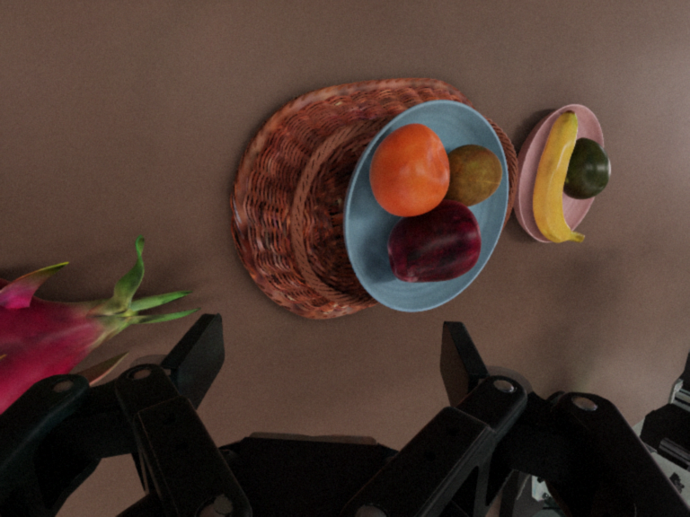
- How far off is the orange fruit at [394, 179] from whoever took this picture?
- 311 mm.
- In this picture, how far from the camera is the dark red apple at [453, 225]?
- 335 mm.
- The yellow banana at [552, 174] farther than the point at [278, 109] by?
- 188 mm.
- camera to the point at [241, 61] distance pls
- 349 mm.
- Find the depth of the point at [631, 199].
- 763 mm.
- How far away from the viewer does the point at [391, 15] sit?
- 410 mm.
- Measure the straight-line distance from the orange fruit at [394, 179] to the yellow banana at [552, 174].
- 356 mm.
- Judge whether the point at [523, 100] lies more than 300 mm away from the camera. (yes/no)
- Yes.
